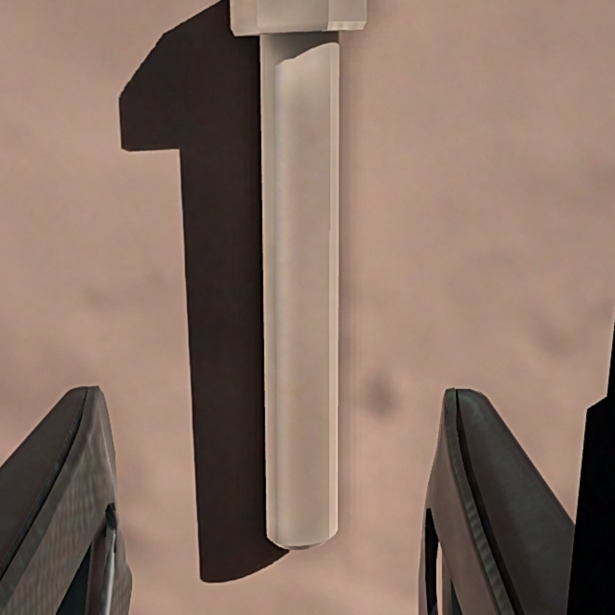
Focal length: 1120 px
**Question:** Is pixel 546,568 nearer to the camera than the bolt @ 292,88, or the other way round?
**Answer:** pixel 546,568

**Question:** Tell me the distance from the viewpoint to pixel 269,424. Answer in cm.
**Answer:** about 15.4cm

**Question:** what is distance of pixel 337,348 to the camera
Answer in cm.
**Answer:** about 15.4cm

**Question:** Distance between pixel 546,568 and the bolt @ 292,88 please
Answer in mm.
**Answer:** about 78mm

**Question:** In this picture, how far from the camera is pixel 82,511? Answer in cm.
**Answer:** about 10.0cm

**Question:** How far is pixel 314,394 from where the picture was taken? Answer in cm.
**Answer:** about 15.1cm

